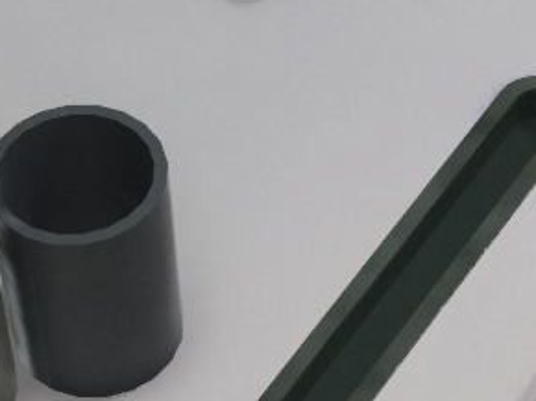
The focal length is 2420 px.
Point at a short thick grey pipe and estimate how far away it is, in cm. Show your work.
Location: (100, 315)
Edge pixels: (62, 107), (117, 393)
Size in pixels = sqrt((117 - 62)^2 + (393 - 107)^2) = 291 px
Real size ≈ 6.9 cm
Depth = focal length * real size / size in pixels = 2420 * 6.9 / 291 = 57.4 cm
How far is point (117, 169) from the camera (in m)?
0.556
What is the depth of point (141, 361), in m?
0.560
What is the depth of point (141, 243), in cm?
52.9
